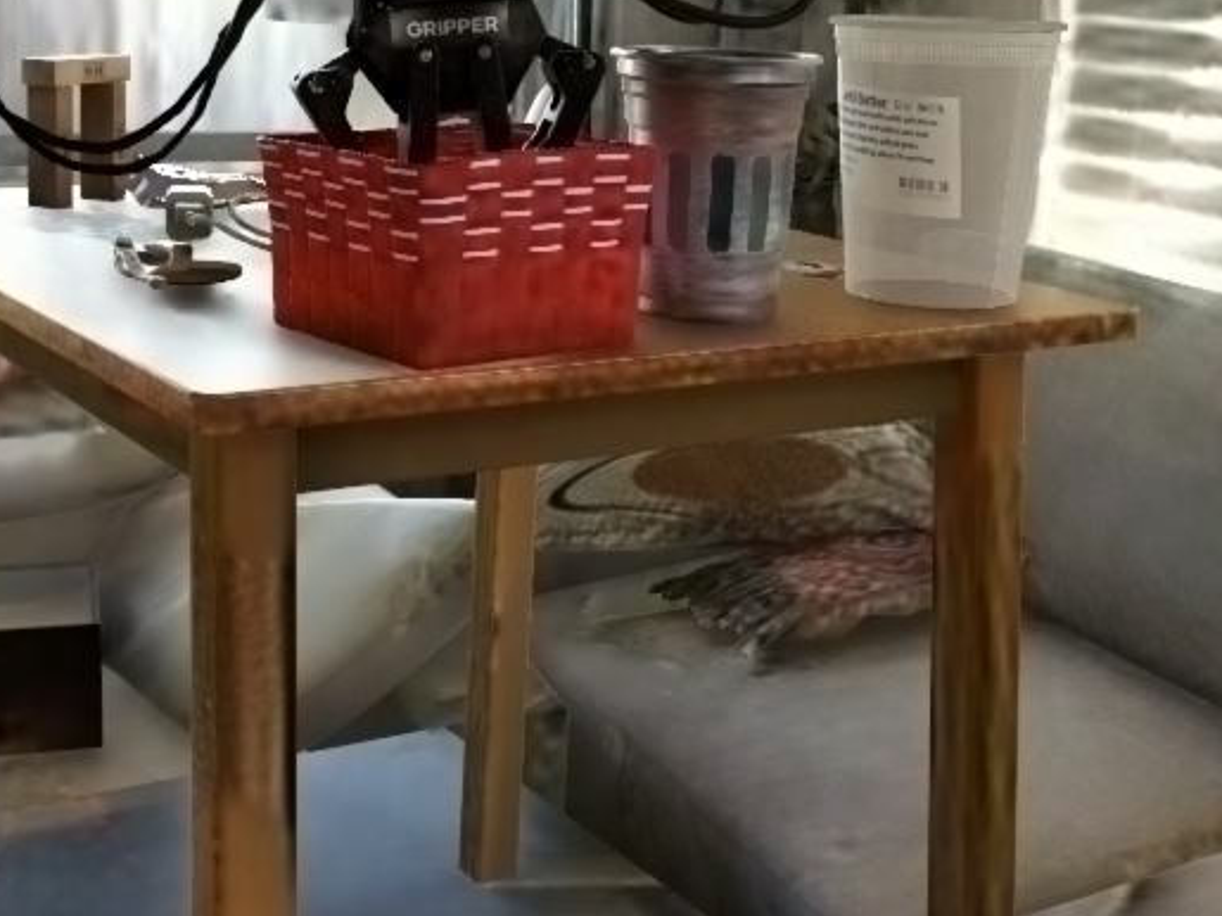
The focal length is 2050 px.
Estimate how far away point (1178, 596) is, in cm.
202.9
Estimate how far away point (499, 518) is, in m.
1.494
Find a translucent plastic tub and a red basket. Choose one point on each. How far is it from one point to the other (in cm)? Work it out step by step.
Translucent plastic tub: at (936, 134), depth ≈ 97.9 cm
Red basket: at (471, 247), depth ≈ 82.0 cm
Difference in the image plane ≈ 21.9 cm
Depth difference = 97.9 - 82.0 = 15.9 cm
Total distance = sqrt(difference in the image plane^2 + depth difference^2) = sqrt(21.9^2 + 15.9^2) = 27.1 cm
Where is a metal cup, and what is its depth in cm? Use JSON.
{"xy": [715, 240], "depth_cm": 93.3}
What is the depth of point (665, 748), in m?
1.971
